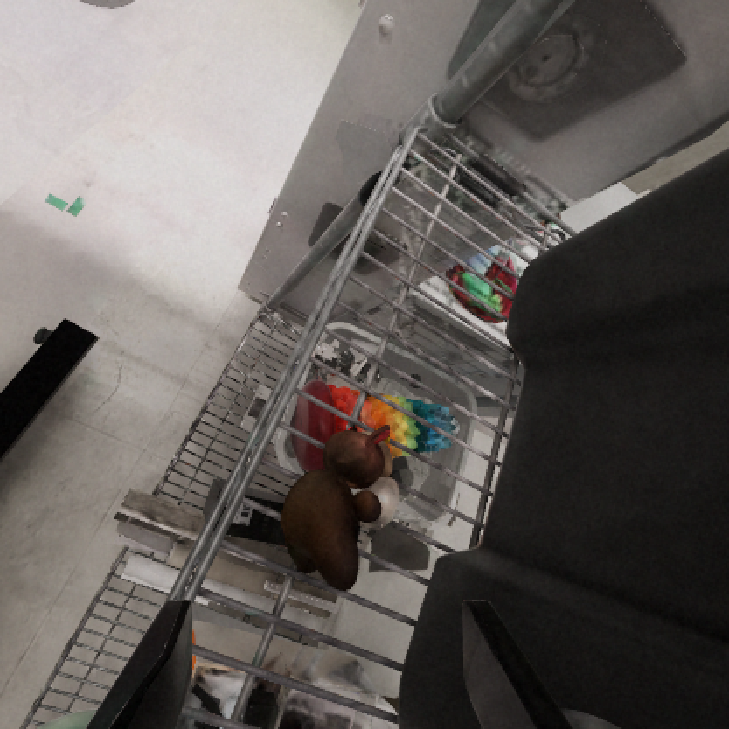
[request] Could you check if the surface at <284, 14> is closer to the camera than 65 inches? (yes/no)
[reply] yes
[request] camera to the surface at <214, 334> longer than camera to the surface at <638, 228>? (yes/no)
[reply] yes
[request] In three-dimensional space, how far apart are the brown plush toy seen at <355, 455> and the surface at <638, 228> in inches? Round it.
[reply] 8 inches
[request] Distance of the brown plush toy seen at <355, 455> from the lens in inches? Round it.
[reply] 7 inches
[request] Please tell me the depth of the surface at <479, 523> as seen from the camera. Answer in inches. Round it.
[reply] 10 inches
